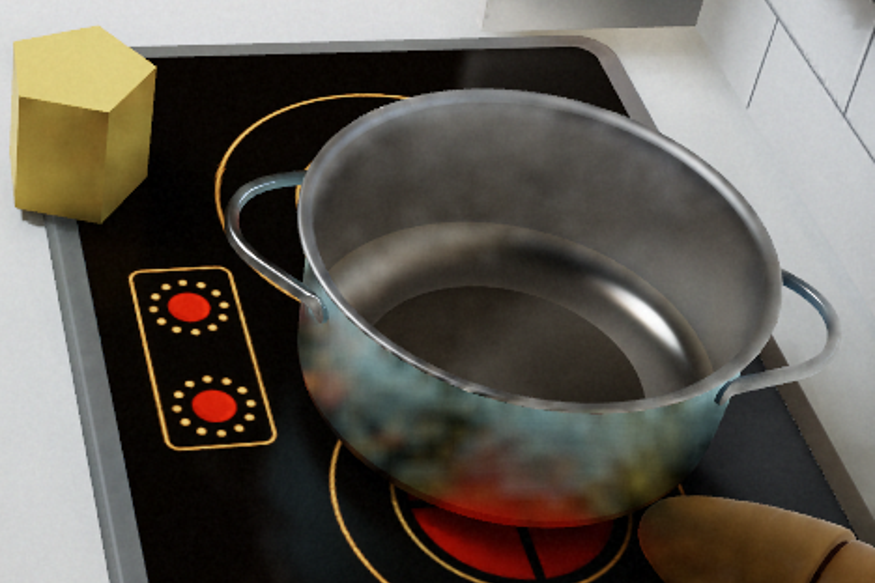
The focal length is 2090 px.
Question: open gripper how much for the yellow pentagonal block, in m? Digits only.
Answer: 0.040

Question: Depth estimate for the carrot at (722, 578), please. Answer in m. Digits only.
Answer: 0.476

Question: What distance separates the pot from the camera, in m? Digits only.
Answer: 0.575

